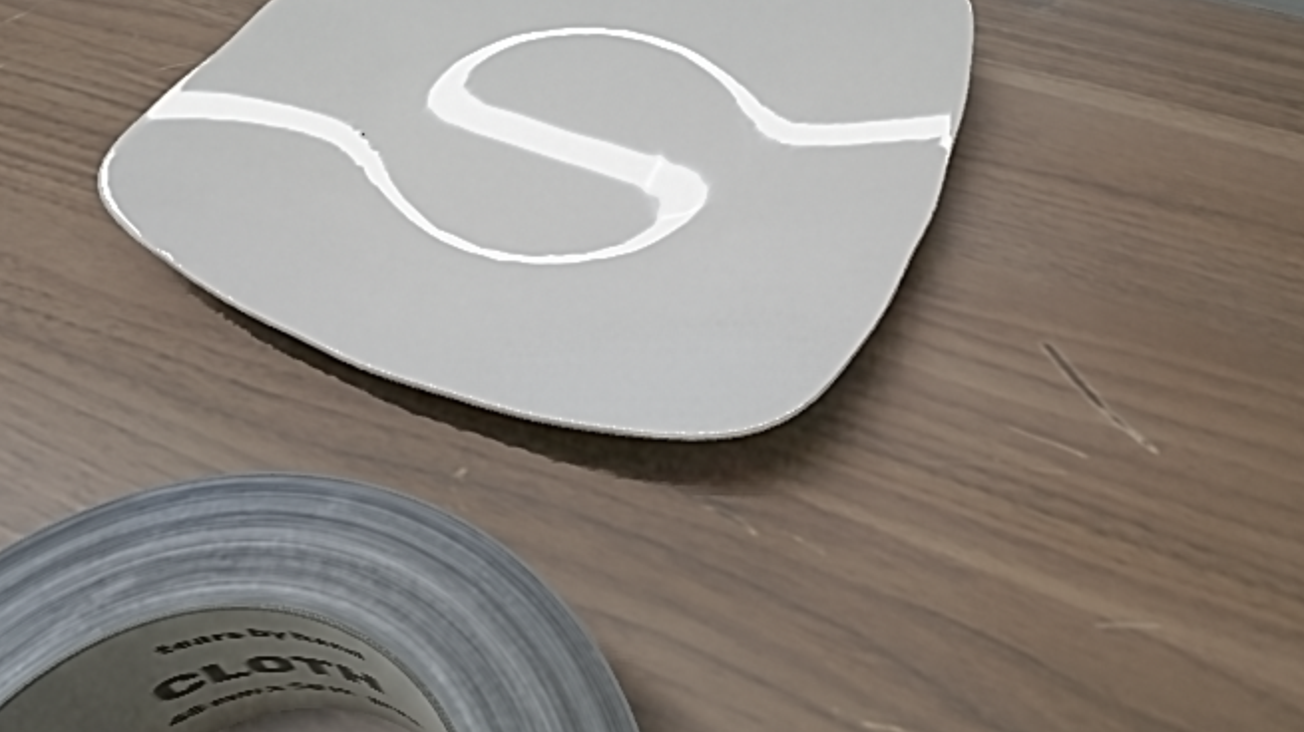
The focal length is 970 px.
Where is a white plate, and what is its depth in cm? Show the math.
Location: (532, 68)
Edges: (195, 67), (921, 237)
Size in the image = √((921 − 195)² + (237 − 67)²) = 746 px
Physical size ≈ 21.5 cm
Depth = focal length × physical size / size in the image = 970 × 21.5 / 746 = 28.0 cm
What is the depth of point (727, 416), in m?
0.210
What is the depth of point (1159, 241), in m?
0.273
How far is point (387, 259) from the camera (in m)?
0.258
